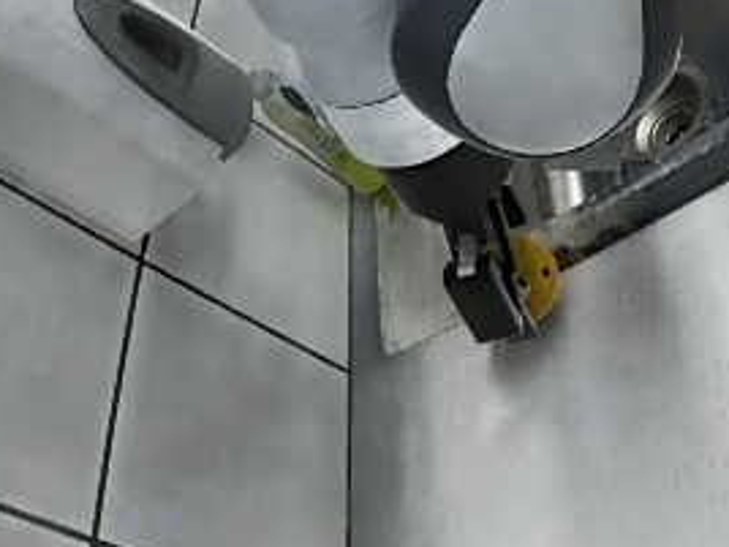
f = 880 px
Prompt: What's the camera's distance to the spot at (x=485, y=439)? Measure in centimetres.
Response: 56.8 cm

Prompt: Can you estimate how far the spot at (x=142, y=23) is from the spot at (x=183, y=385)? Measure in centimetres.
Response: 23.5 cm

Prompt: Camera-to-spot at (x=153, y=502) range? Measure in centimetres.
Response: 50.7 cm

Prompt: Could you estimate how far the spot at (x=167, y=493) is from the camera? Measure in centimetres.
Response: 51.7 cm

Prompt: Depth estimate for the spot at (x=613, y=235), please. Measure in centimetres.
Response: 56.2 cm

Prompt: quick q: the spot at (x=461, y=39) farther from cam than the spot at (x=142, y=23)? (Y/N)
Response: N

Prompt: depth from camera for the spot at (x=183, y=385)
Measure in centimetres.
Response: 56.7 cm

